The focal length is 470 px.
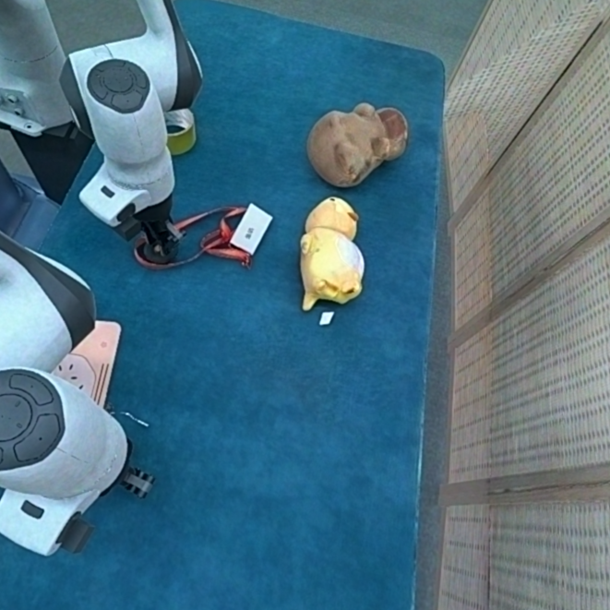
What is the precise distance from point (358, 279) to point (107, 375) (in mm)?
442

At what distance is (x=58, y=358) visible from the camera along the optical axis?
0.417m

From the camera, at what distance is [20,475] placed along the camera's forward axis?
1.037 feet

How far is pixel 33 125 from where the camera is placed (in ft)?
2.990

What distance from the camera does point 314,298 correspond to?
0.826 m

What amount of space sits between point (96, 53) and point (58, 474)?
498 mm

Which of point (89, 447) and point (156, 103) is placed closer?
point (89, 447)

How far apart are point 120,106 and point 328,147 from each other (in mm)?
451

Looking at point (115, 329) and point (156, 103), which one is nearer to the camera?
point (156, 103)

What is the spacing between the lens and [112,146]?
1.811 ft

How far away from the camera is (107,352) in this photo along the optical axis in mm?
758

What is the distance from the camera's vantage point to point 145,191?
626 mm

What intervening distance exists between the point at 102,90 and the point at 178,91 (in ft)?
0.435

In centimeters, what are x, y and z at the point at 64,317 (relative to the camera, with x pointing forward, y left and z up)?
(40.3, 21.1, -1.1)

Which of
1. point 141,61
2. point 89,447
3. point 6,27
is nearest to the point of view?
point 89,447

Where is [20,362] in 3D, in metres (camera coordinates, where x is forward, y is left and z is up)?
(0.381, 0.235, -0.047)

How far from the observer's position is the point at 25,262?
1.238 ft

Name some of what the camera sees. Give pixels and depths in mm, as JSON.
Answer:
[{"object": "brown plush toy", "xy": [365, 139], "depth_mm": 884}, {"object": "orange lanyard", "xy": [253, 230], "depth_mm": 881}, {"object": "yellow plush toy", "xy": [329, 231], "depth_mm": 814}]
